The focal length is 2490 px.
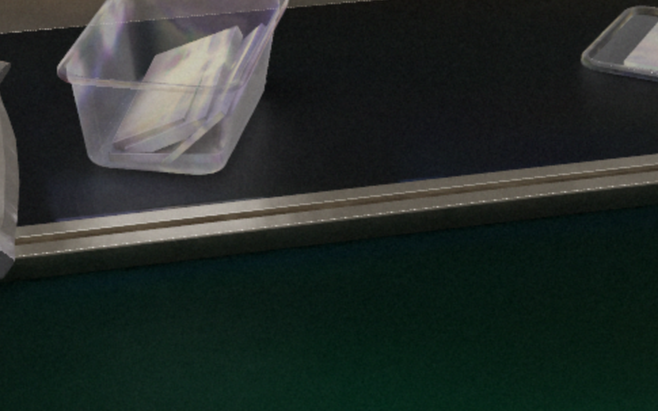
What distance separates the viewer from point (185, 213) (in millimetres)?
1438

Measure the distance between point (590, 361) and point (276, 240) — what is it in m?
0.213

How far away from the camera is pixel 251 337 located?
4.381 feet

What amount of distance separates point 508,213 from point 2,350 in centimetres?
32.0

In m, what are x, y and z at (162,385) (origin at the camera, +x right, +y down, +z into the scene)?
(-0.086, 0.093, 1.288)

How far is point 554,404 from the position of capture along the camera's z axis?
4.173 feet

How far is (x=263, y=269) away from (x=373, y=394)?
15.2 centimetres

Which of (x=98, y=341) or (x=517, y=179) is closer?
(x=98, y=341)

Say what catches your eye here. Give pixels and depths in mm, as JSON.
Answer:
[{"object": "clear plastic box", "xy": [147, 11], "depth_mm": 1602}]

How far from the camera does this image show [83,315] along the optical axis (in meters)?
1.356

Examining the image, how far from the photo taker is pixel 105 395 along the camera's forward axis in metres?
1.279

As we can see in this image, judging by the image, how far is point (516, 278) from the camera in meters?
1.398

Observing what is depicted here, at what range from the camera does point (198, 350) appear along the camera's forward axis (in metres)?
1.321

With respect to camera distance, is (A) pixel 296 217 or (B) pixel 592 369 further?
(A) pixel 296 217

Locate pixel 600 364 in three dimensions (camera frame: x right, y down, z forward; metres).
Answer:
(0.143, 0.084, 1.310)

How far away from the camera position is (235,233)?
141.8cm

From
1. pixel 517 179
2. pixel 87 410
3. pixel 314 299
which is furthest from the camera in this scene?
pixel 517 179

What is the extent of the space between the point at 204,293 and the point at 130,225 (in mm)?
73
